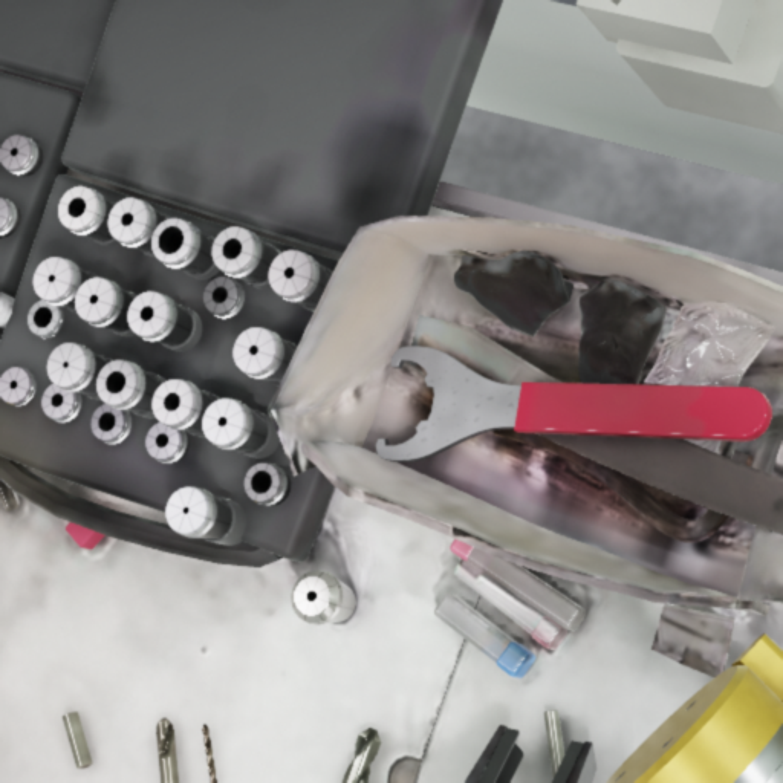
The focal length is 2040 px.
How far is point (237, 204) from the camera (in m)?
1.280
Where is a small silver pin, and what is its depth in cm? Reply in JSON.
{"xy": [549, 719], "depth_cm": 116.1}
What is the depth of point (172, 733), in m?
1.261
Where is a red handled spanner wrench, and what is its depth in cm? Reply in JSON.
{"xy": [731, 418], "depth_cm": 109.5}
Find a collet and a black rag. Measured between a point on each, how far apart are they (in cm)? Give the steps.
Collet: pixel (181, 516), depth ≈ 120.3 cm
Black rag: pixel (626, 346), depth ≈ 113.6 cm
Difference across the image ≈ 27.2 cm
Depth difference = 120.3 − 113.6 = 6.7 cm
Total distance = √(difference across the image² + depth difference²) = √(27.2² + 6.7²) = 28.0 cm
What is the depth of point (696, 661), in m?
1.101
